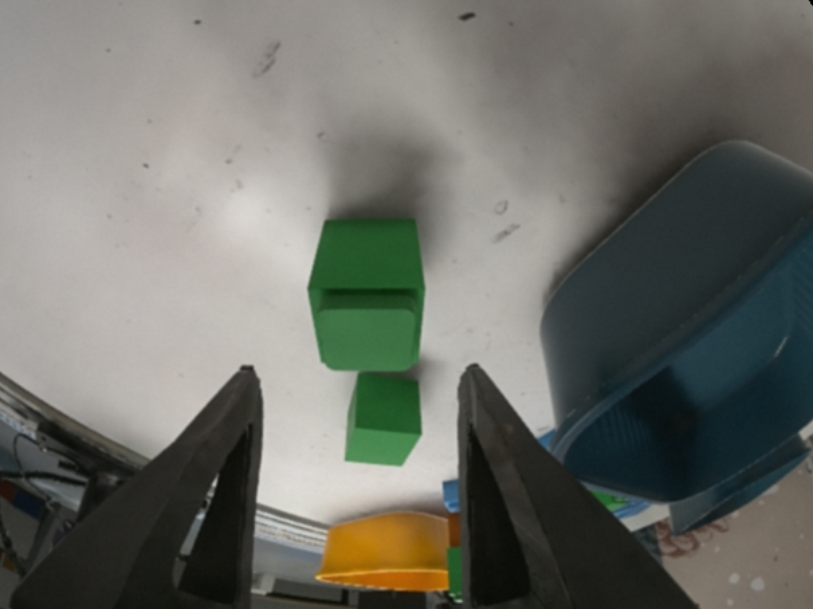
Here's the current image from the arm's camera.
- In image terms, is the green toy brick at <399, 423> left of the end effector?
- No
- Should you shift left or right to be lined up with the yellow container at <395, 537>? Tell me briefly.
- That's right.
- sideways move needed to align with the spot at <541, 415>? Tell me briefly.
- Approximately 0.109 m right.
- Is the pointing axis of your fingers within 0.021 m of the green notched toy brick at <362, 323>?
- Yes
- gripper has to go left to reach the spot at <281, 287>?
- Yes
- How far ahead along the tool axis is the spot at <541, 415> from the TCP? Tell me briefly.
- Estimated 0.056 m.
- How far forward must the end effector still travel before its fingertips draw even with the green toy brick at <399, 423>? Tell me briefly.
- Roughly 0.031 m ahead of the tips.
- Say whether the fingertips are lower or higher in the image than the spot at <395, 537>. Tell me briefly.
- The fingertips are higher in the image.
